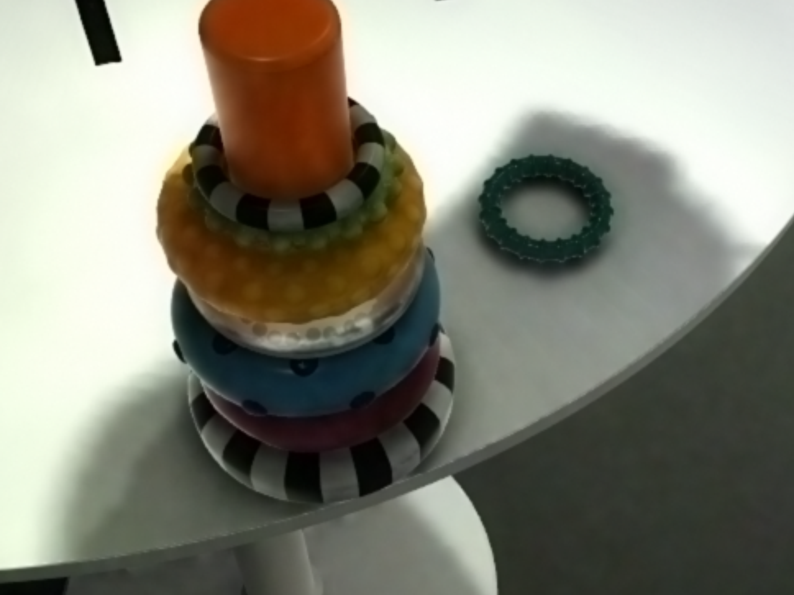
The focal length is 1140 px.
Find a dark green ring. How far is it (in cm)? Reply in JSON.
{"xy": [594, 182], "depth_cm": 53.6}
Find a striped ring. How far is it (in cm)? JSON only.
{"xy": [369, 177], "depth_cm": 35.3}
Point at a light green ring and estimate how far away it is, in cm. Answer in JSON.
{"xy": [278, 241], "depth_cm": 34.5}
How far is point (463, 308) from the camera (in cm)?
50.1
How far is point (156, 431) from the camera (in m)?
0.454
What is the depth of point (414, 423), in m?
0.439
